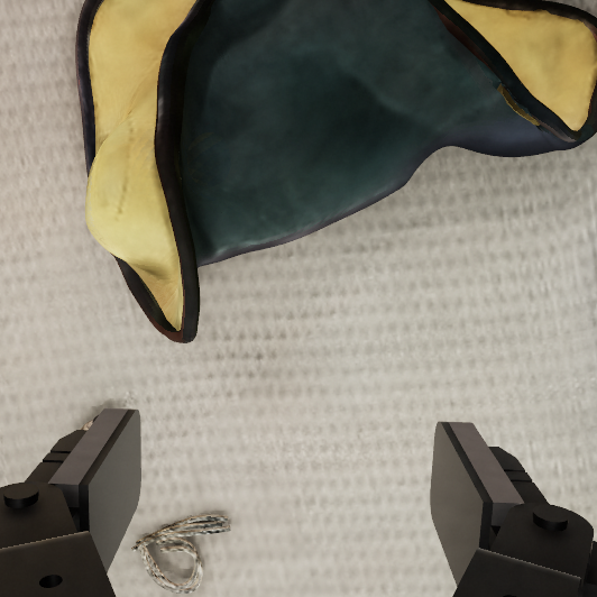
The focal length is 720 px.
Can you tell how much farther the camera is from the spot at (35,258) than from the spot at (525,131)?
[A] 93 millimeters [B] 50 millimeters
[A] 93 millimeters
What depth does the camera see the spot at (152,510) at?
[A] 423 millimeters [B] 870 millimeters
[A] 423 millimeters
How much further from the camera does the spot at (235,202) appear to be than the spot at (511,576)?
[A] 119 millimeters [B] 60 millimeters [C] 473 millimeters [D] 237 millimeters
[D] 237 millimeters
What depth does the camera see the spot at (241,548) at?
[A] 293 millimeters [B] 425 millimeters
[B] 425 millimeters
